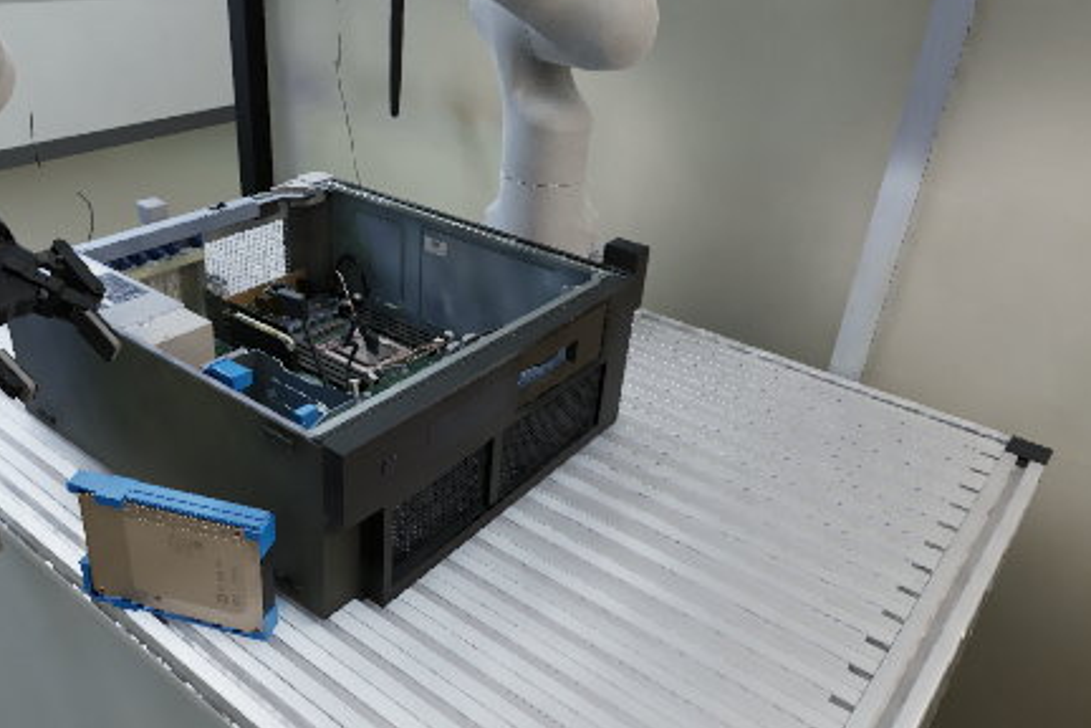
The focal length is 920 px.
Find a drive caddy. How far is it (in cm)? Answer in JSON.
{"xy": [155, 572], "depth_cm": 69.5}
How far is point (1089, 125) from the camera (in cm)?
102.5
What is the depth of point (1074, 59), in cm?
101.3
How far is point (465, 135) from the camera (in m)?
1.607
